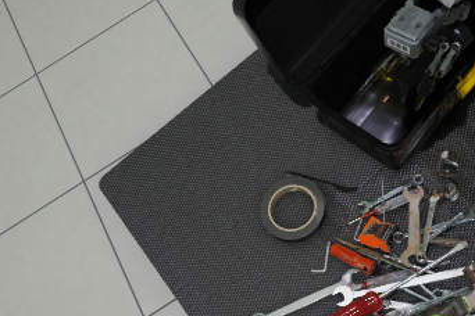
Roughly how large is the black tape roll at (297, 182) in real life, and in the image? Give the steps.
Physical span ~ 11.0 cm
Edge pixels: (259, 209), (326, 209)
Span in the image = 326 - 259 = 67 px
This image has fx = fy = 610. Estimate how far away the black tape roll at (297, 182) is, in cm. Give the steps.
Depth = focal length * physical span / span in the image = 610 * 11.0 / 67 = 100.1 cm
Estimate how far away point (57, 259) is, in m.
1.089
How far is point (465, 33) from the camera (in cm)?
68.3
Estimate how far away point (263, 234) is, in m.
1.011
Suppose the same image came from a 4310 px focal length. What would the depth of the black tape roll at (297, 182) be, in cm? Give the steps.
Depth = focal length * physical span / span in the image = 4310 * 11.0 / 67 = 707.6 cm
